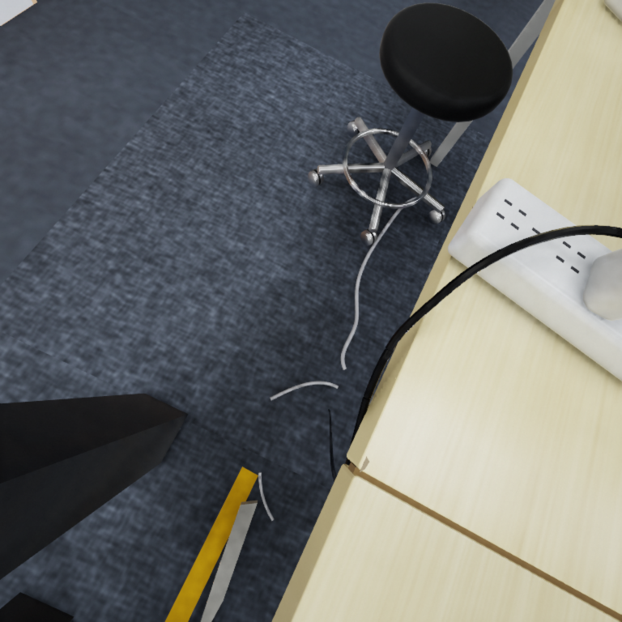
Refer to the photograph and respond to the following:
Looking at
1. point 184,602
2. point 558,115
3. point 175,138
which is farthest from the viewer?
point 175,138

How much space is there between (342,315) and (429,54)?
705mm

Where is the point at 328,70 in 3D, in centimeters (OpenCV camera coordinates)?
(7.8, -107.7, 124.1)

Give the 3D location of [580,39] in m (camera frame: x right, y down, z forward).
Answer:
(0.279, -0.282, 0.287)

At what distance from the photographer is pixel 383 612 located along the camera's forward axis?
0.136m

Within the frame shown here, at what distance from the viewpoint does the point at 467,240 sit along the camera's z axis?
0.172 metres

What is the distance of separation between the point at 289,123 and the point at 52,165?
0.861m

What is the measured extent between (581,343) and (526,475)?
0.092 meters

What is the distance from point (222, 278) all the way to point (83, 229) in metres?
0.472

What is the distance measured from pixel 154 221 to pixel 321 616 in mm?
1074

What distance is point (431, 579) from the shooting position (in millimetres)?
143

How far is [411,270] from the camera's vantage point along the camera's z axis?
104.2 cm

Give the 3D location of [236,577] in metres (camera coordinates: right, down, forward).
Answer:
(-0.197, 0.700, 0.728)

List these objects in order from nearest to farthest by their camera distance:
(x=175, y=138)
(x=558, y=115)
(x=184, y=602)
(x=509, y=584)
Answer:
(x=509, y=584), (x=558, y=115), (x=184, y=602), (x=175, y=138)

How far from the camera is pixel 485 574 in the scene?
0.147 meters

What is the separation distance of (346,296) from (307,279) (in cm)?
15.1

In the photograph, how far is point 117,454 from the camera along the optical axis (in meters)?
0.458

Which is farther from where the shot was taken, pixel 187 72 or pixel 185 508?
pixel 187 72

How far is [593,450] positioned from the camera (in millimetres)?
174

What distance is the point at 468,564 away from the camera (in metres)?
0.147

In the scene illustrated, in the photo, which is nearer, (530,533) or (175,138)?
(530,533)

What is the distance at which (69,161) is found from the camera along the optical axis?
0.955m
